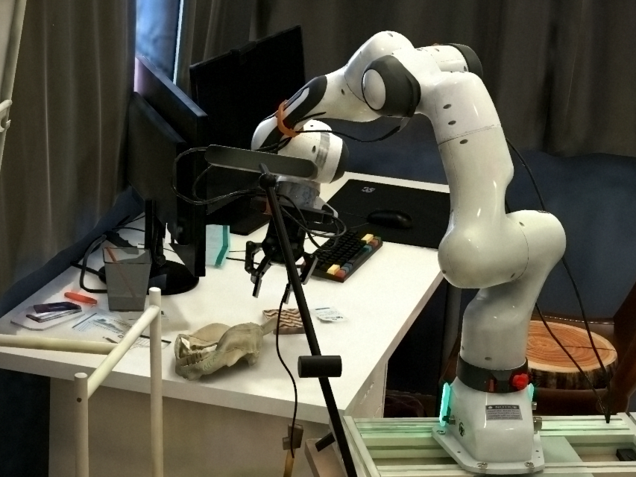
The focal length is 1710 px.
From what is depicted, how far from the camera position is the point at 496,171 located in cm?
277.2

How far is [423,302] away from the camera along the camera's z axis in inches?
145.69

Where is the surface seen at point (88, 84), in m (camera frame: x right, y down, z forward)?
(-0.465, -0.312, 3.475)

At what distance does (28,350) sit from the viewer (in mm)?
3261

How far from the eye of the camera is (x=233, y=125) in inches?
155.72

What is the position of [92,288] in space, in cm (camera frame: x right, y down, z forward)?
(-47.4, 10.6, 359.9)

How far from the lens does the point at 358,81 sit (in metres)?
2.98

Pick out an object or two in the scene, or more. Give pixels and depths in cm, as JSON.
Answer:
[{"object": "grey pen holder", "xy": [132, 288], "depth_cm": 346.4}]

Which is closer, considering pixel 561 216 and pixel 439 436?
pixel 439 436

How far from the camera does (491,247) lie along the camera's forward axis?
2.72 meters

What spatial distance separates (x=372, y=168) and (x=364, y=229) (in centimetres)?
56.6

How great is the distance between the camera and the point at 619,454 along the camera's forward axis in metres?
2.95

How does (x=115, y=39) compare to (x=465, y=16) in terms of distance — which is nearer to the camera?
(x=115, y=39)

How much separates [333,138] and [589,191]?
4.828 feet

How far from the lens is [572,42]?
427.0cm

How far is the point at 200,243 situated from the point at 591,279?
1.55m

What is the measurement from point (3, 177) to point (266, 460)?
2.369ft

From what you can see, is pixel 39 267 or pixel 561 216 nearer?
pixel 39 267
